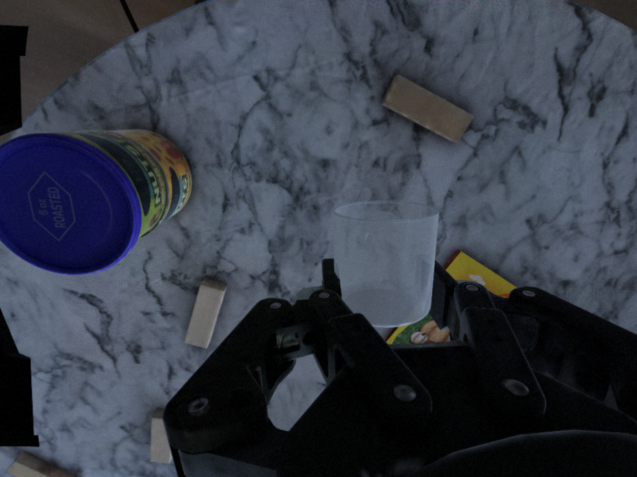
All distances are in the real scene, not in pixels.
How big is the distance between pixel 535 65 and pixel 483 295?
27.3 cm

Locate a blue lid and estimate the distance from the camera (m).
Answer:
[63, 220], 0.202 m

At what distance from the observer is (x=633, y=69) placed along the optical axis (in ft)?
0.96

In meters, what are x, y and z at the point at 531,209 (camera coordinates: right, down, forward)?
(0.215, -0.029, 0.334)

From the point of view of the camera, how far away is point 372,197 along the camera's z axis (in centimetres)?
32.6

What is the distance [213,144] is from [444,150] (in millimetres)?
215

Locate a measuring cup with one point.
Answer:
[371,239]

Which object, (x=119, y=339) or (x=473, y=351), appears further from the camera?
(x=119, y=339)

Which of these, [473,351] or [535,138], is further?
[535,138]

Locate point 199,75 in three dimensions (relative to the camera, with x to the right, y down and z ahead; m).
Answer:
(-0.102, -0.139, 0.286)

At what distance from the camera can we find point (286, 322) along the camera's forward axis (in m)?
0.12

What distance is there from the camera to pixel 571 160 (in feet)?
1.04

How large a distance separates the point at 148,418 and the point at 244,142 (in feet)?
1.19

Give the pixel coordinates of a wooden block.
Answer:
(201, 318)

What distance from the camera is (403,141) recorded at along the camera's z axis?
1.013ft

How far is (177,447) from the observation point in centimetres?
7.6

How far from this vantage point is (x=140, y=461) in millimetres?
437

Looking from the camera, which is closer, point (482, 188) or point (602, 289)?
point (482, 188)

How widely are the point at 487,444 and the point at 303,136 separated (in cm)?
29.0

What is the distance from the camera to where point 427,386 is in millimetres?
84
